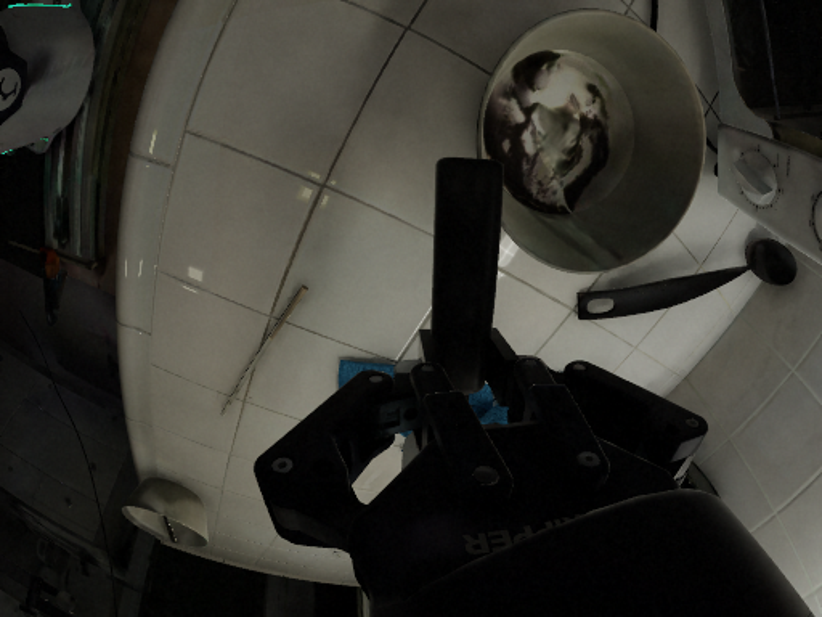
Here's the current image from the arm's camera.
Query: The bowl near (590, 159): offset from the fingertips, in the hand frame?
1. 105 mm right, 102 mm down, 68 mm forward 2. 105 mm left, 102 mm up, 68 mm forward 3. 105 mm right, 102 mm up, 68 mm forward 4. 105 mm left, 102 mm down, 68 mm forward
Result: 3
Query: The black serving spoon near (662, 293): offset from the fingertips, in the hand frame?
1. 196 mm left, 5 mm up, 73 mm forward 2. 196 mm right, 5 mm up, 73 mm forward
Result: 2
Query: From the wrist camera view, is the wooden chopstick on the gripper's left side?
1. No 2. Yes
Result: 2
